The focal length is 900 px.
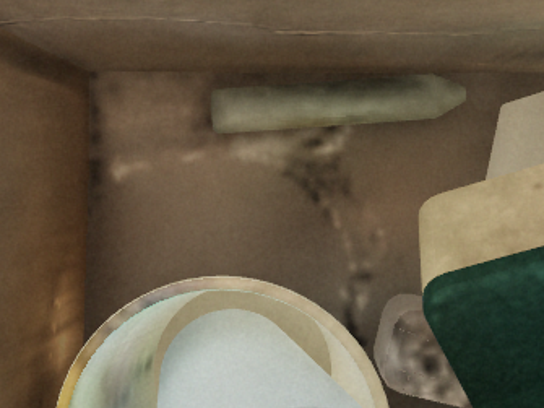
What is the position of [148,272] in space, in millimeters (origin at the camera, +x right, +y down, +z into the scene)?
(-37, 20, 267)

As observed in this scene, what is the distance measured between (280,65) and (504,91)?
68mm

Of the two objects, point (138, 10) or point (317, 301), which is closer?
point (138, 10)

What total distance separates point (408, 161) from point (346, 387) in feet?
0.228

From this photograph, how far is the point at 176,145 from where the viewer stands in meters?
0.265

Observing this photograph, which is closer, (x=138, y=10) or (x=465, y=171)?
(x=138, y=10)

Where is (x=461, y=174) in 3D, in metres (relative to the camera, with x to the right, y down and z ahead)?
(0.056, -0.009, 0.263)

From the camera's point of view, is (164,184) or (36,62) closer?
(36,62)

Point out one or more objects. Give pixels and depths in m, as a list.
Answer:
- stick [307,109]: 0.251 m

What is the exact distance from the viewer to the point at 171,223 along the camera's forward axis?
0.872ft

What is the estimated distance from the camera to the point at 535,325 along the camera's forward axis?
0.174m

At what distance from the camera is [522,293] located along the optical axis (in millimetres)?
169

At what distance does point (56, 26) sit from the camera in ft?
0.624

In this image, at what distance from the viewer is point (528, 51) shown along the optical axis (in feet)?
0.689

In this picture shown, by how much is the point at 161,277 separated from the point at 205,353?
0.064 m

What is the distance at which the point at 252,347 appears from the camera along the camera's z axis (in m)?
0.200

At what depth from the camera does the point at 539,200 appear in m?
0.177

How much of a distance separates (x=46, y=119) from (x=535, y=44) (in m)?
0.120
